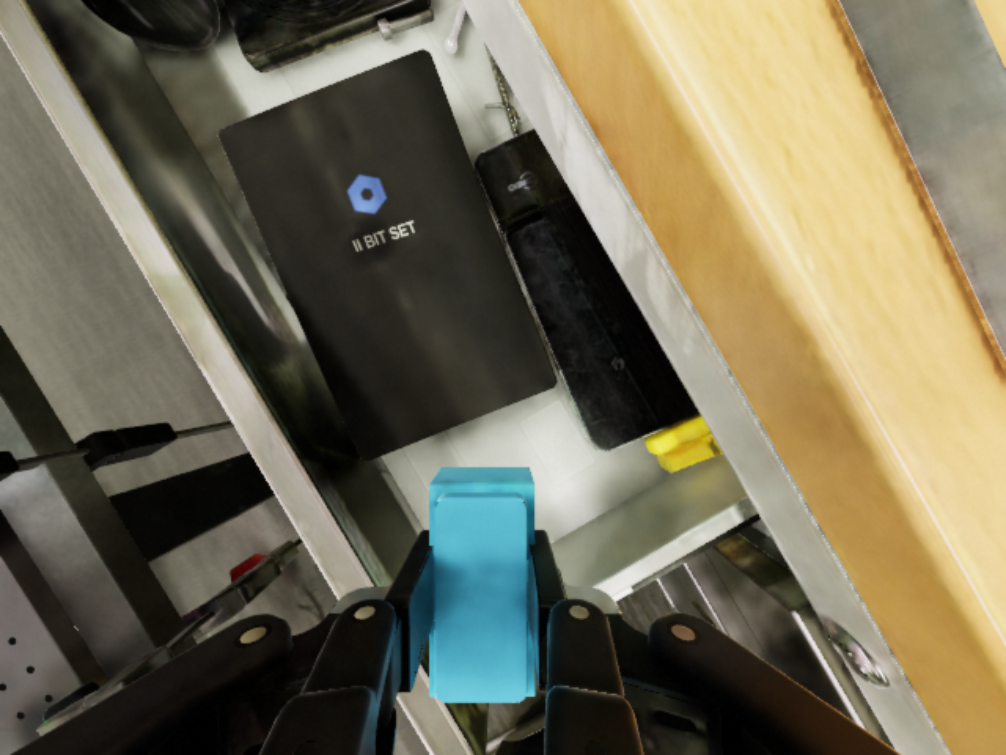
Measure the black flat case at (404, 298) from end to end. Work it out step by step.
Physical size ≈ 19.9 cm
Endpoints: (321, 88), (455, 425)
Size in the image = √((455 − 321)² + (425 − 88)²) = 363 px
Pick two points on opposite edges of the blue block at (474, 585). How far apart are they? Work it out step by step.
Physical size ≈ 2.7 cm
Endpoints: (433, 585), (527, 585)
Size in the image = 527 − 433 = 94 px
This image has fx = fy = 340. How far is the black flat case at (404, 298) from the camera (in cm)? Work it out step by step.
Depth = focal length × physical size ÷ size in the image = 340 × 19.9 ÷ 363 = 18.6 cm
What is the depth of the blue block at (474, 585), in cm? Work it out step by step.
Depth = focal length × physical size ÷ size in the image = 340 × 2.7 ÷ 94 = 9.8 cm
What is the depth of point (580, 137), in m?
0.117
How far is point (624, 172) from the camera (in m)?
0.106
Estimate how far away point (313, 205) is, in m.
0.187
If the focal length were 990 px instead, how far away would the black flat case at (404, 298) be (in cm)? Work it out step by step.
Depth = focal length × physical size ÷ size in the image = 990 × 19.9 ÷ 363 = 54.3 cm
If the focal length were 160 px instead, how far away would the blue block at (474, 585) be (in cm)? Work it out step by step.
Depth = focal length × physical size ÷ size in the image = 160 × 2.7 ÷ 94 = 4.6 cm
